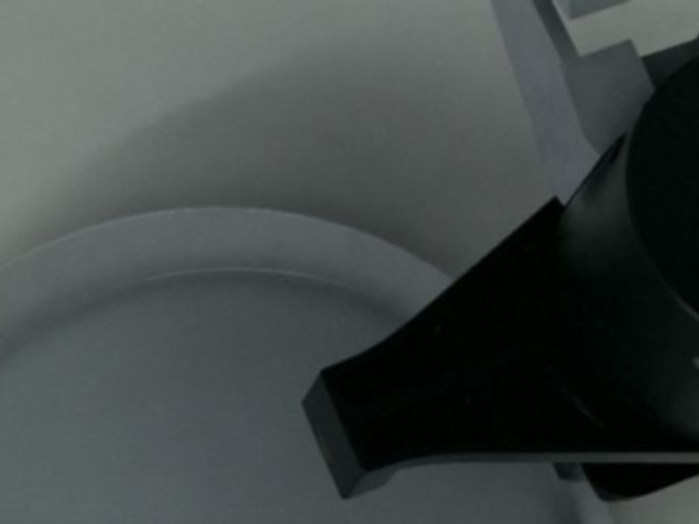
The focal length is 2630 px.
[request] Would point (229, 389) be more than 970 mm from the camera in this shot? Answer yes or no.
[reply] No
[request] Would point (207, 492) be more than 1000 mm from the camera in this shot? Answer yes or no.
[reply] No
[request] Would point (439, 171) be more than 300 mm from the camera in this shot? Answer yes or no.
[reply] Yes
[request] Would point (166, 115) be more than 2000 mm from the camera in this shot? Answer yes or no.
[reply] No
